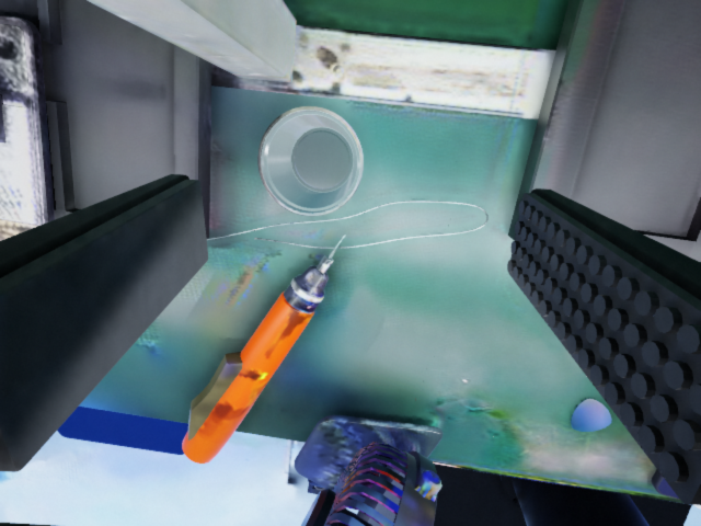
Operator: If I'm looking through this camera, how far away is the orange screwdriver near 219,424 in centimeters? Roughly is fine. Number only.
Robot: 34
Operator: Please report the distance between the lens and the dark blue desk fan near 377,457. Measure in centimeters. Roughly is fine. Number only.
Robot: 27
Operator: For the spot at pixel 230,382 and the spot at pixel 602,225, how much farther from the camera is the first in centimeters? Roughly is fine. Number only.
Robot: 26
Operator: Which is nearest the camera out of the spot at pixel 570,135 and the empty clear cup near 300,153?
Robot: spot at pixel 570,135
